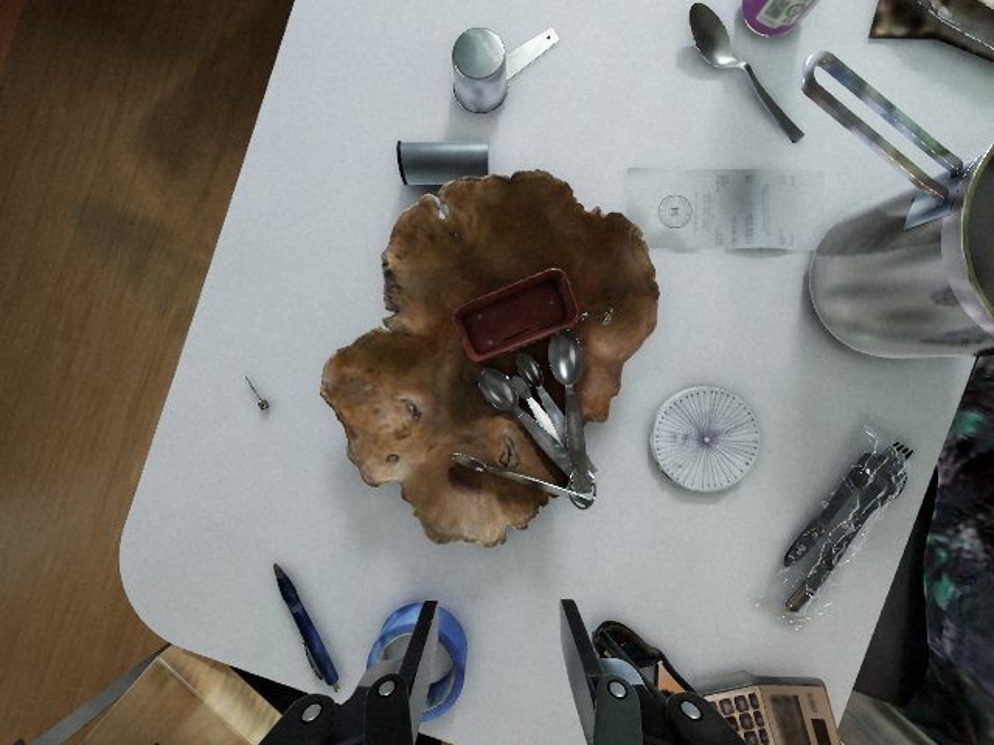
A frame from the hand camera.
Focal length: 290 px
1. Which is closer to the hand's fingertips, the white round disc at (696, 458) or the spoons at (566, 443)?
The spoons
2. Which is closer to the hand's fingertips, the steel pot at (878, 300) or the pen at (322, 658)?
The pen
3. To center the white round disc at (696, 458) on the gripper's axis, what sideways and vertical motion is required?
Right: 19.3 cm and up: 4.0 cm
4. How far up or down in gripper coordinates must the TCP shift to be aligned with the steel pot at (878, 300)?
Up: 17.9 cm
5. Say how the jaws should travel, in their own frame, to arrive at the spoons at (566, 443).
Right: 5.8 cm, up: 6.1 cm and forward: 11.0 cm
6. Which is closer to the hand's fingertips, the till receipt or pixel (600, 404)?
Pixel (600, 404)
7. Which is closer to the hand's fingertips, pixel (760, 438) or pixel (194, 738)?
Pixel (760, 438)
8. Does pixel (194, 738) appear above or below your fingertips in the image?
Below
